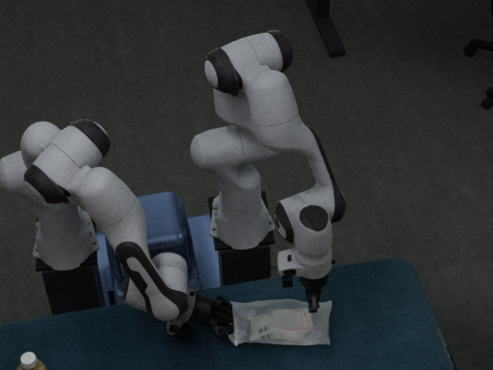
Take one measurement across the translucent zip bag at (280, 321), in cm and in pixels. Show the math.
True span ≈ 24.2 cm
Endpoints: (233, 322), (328, 321)
Apparent span = √((328 − 233)² + (322 − 321)²) = 95 px
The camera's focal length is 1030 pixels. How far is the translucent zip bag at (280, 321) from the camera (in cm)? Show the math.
Distance from the camera = focal length × true span ÷ apparent span = 1030 × 24.2 ÷ 95 = 262.4 cm
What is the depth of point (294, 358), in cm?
261.8
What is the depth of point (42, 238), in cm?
280.8
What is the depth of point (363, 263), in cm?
283.6
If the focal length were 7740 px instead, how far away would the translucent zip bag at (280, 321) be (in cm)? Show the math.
Distance from the camera = focal length × true span ÷ apparent span = 7740 × 24.2 ÷ 95 = 1971.7 cm
